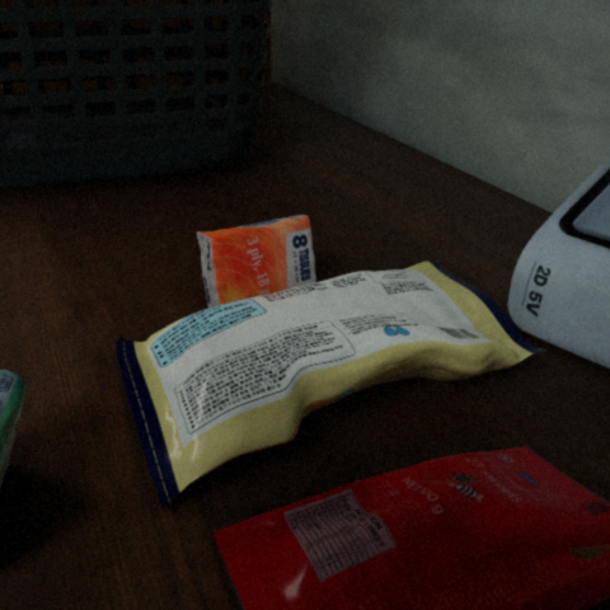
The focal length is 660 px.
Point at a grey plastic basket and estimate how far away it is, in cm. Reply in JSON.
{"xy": [186, 137], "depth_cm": 62.0}
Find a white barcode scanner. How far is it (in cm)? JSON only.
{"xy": [581, 271], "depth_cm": 37.0}
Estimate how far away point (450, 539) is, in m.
0.247
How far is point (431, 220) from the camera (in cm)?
56.6
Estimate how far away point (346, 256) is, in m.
0.502
